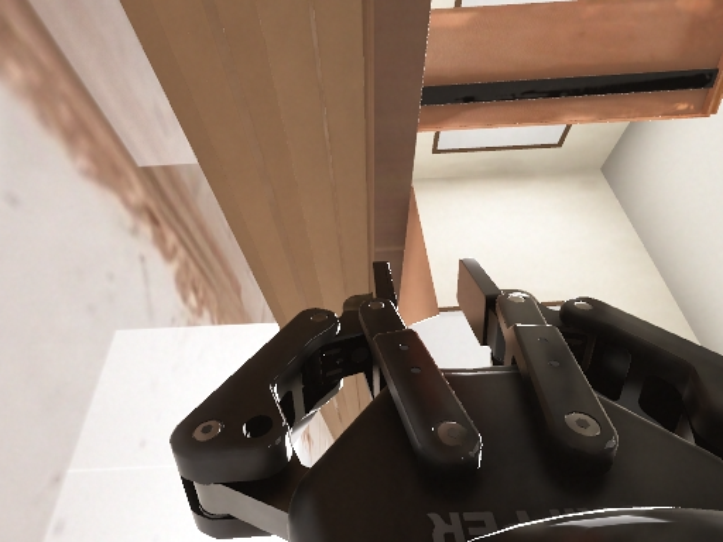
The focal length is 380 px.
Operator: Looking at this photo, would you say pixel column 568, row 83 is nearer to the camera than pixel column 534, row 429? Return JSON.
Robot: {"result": false}
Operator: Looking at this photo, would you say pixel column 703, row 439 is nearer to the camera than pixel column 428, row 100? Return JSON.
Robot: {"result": true}
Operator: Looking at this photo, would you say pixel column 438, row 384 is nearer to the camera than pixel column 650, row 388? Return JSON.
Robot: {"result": true}
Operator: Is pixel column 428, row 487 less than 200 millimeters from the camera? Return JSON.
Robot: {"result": true}
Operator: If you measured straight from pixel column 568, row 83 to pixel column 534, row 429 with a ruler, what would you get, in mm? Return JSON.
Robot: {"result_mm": 730}
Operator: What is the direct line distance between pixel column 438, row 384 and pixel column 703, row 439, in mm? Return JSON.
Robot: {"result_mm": 58}
